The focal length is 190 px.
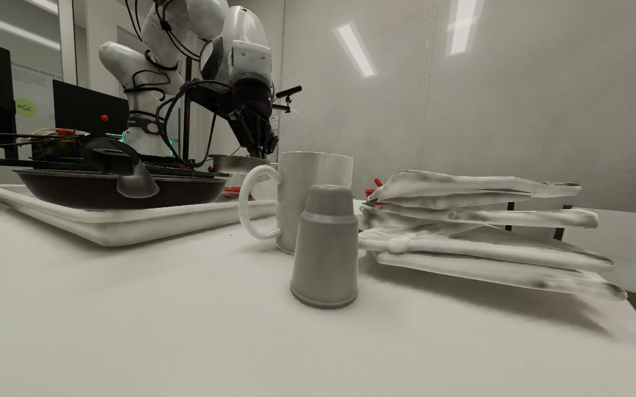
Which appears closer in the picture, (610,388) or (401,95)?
(610,388)

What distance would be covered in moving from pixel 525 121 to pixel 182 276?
145.7 cm

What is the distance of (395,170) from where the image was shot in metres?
1.26

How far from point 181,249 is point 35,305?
8.5 centimetres

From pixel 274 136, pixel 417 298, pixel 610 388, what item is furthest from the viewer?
pixel 274 136

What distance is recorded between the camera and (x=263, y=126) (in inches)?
15.06

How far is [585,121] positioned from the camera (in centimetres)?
84.4

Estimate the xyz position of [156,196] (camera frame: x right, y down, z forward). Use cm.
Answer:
(-26.8, -0.4, 31.2)

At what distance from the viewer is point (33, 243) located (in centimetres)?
17.1

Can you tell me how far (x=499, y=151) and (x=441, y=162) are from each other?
0.26 m

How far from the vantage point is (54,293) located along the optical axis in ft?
0.35

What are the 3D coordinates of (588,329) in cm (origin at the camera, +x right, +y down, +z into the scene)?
(15.1, 7.4, 10.5)

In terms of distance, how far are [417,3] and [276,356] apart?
69.78 inches

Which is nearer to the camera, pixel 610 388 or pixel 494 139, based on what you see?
pixel 610 388

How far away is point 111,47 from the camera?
636mm

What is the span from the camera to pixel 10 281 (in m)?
0.12

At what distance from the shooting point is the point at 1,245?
6.43 inches
